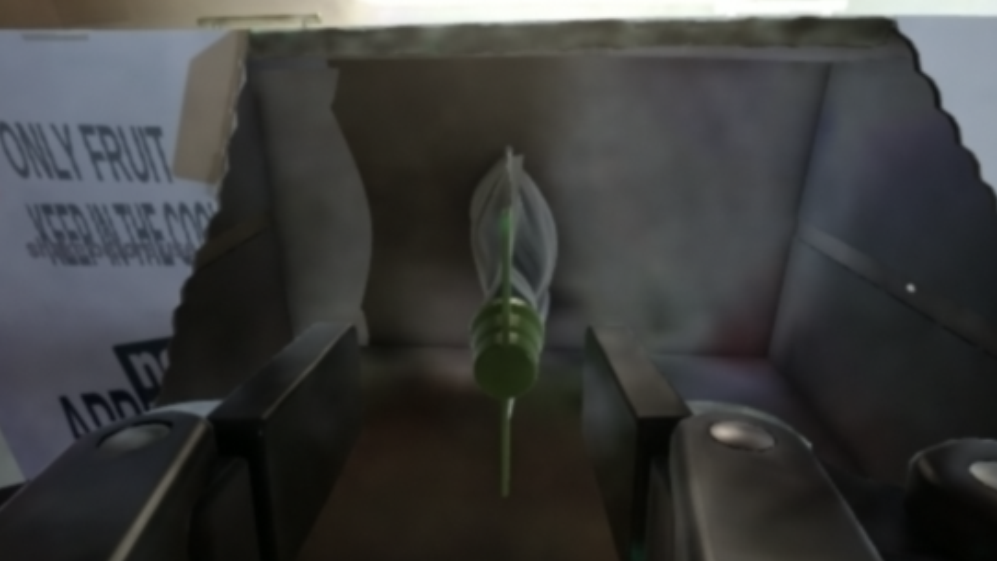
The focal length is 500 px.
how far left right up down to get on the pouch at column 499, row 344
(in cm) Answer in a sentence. The move is 0.5 cm to the right and 0.3 cm up.
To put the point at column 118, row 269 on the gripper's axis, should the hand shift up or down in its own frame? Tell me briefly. The gripper should go up.
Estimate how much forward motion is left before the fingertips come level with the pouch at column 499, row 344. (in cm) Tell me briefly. Around 0.7 cm forward.
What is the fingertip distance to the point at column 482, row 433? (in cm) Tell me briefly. Distance is 11.1 cm.
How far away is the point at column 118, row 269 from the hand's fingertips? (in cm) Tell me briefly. It measures 7.0 cm.
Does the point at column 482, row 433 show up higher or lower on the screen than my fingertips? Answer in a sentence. The point at column 482, row 433 is lower in the photo.
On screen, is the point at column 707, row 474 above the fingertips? No.
